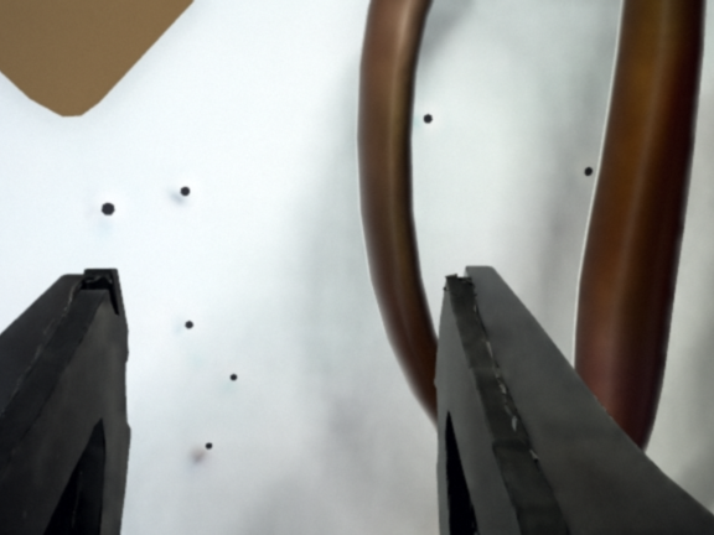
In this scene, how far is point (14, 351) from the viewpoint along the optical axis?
0.267ft

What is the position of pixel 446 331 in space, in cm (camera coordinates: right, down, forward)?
(0.8, 0.6, 9.2)

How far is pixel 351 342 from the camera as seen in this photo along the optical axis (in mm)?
195

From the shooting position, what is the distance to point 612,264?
15.4 centimetres

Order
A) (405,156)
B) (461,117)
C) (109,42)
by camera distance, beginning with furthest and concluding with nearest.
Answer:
(461,117)
(109,42)
(405,156)

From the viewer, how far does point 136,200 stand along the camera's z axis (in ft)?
0.589

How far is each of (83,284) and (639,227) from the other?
0.088m

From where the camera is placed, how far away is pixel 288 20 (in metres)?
0.178

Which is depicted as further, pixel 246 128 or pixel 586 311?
pixel 246 128

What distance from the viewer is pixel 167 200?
18.1cm

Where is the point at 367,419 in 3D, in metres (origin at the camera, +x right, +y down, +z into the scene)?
(0.002, 0.029, 0.200)

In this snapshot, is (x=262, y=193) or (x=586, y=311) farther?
(x=262, y=193)

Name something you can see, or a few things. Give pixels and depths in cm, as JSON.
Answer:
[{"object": "dark red handled scissors", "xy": [642, 261], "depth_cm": 15.3}]

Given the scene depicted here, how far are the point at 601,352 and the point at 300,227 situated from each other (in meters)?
0.060

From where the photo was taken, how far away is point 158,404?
0.621ft

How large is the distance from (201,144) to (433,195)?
0.144ft

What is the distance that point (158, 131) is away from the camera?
178 millimetres

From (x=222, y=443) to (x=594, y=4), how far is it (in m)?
0.107
